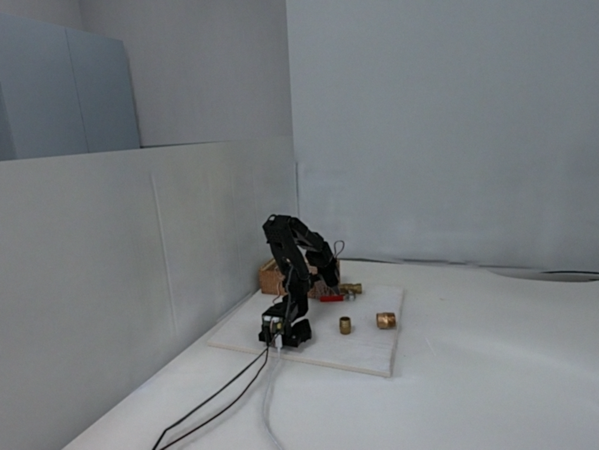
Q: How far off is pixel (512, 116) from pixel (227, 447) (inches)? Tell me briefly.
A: roughly 41.5 in
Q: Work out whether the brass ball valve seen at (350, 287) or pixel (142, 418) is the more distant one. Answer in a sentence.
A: That's the brass ball valve seen at (350, 287).
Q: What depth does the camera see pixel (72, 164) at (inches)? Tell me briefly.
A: About 22.2 in.
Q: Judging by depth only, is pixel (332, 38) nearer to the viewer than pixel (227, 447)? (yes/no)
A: no
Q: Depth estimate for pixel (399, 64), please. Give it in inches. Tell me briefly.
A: 43.9 in.
